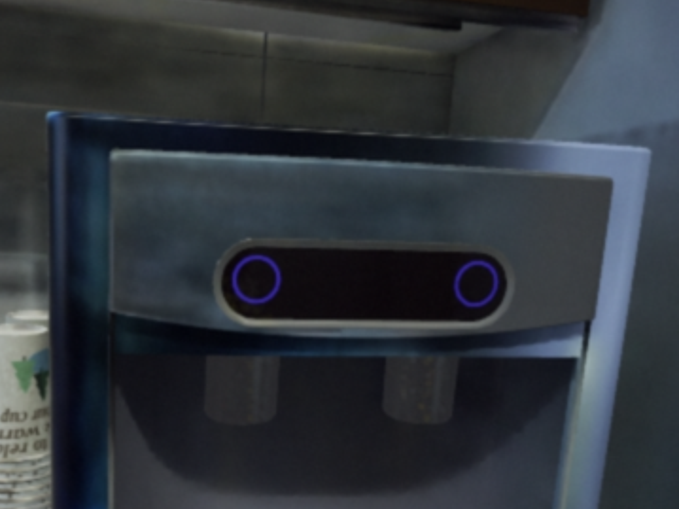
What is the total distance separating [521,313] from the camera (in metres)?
0.392

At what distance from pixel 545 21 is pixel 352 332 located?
1.592 feet

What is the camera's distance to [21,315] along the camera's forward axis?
68.6 centimetres

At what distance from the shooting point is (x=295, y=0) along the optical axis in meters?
0.645

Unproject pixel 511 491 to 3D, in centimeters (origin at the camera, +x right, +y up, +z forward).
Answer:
(12.2, -17.1, 45.7)

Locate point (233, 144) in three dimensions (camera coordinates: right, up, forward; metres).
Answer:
(-0.059, 0.058, 0.355)

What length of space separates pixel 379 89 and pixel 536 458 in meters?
0.688

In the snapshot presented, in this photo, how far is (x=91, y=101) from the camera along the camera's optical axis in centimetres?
90.3

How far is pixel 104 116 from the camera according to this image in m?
0.343

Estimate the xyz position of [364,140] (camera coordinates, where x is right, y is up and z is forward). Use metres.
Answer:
(0.012, 0.061, 0.370)

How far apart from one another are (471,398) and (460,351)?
96 mm

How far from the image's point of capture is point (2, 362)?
1.774 ft

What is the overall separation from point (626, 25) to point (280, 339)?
0.498m

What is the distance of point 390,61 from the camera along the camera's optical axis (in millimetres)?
1011

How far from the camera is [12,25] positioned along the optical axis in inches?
34.27

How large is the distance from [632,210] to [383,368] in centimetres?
19.0

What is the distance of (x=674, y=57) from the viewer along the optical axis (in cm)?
60.3
